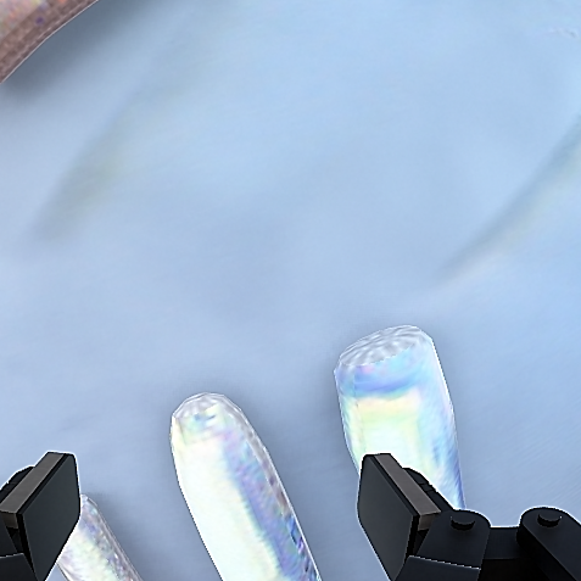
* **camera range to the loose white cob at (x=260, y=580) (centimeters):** 17.9
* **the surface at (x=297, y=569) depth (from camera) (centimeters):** 18.7
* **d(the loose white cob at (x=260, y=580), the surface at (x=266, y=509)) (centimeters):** 3.7
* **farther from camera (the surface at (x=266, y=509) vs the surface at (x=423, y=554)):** surface at (x=266, y=509)
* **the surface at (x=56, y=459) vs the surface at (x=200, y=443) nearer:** surface at (x=56, y=459)
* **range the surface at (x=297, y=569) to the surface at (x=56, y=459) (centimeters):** 13.8
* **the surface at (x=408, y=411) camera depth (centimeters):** 17.6
